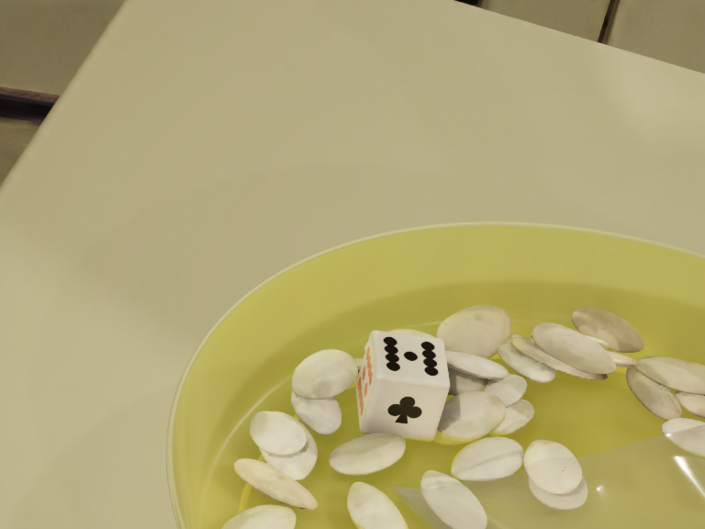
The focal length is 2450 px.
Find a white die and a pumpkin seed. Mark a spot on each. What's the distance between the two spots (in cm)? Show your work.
White die: at (398, 405), depth ~ 49.5 cm
Pumpkin seed: at (604, 322), depth ~ 53.7 cm
Gap across the image ~ 4.8 cm
Depth gap = 53.7 - 49.5 = 4.2 cm
Total distance = sqrt(gap across the image**2 + depth gap**2) = sqrt(4.8**2 + 4.2**2) = 6.4 cm
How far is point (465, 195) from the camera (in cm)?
58.6
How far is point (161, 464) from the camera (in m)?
0.483
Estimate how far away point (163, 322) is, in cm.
52.0
